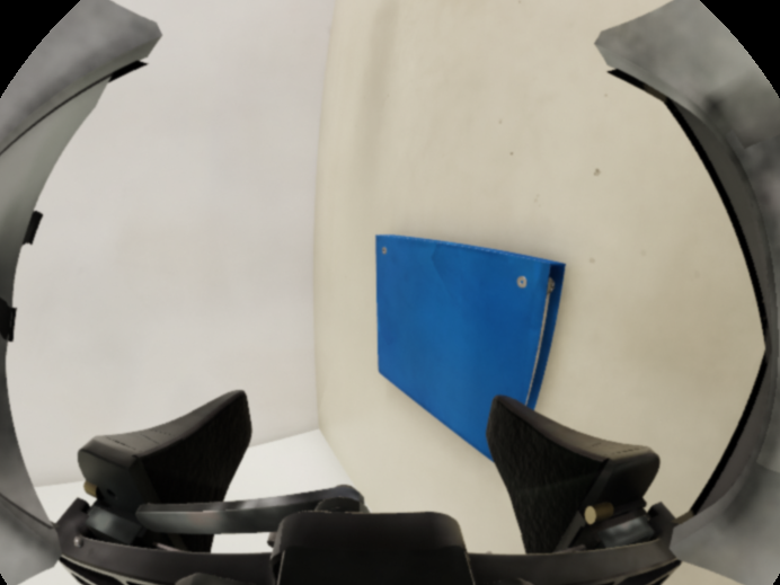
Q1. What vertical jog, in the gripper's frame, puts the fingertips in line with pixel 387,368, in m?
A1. 0.066 down

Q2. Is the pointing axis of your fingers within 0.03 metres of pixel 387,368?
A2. nope

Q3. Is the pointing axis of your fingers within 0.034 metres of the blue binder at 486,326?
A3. nope

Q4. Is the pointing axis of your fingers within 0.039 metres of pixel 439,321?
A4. nope

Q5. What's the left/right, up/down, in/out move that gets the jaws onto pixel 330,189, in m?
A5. 0.061 left; 0.144 up; 0.364 forward

